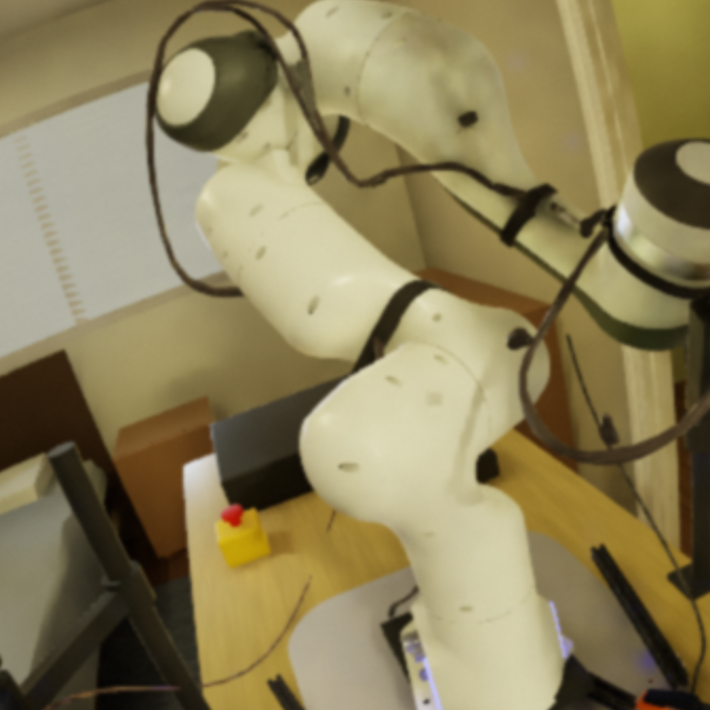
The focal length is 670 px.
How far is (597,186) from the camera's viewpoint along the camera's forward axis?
1.634m

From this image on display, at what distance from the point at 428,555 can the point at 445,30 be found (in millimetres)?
425

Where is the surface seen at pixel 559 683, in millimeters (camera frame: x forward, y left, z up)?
(607, -211, -334)

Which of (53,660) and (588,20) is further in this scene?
(588,20)

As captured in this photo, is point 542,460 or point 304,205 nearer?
point 304,205

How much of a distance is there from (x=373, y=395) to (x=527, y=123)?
64.55 inches

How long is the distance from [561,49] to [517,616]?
148.3 centimetres

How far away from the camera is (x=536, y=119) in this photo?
71.17 inches

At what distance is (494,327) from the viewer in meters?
0.546

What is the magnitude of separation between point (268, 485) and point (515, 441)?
1.588 feet

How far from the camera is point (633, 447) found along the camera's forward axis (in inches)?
11.63

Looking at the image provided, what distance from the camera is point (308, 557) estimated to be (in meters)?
1.075

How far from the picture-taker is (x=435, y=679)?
597mm

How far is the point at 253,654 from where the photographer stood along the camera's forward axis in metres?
0.871

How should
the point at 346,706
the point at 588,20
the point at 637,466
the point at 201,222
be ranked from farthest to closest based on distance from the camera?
the point at 637,466 > the point at 588,20 > the point at 346,706 > the point at 201,222

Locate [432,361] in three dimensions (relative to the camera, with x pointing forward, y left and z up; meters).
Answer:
(0.504, -0.059, -0.004)

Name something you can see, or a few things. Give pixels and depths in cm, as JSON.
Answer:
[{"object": "stop button box", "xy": [243, 536], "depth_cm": 109.1}]

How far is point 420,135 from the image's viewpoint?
51.0cm
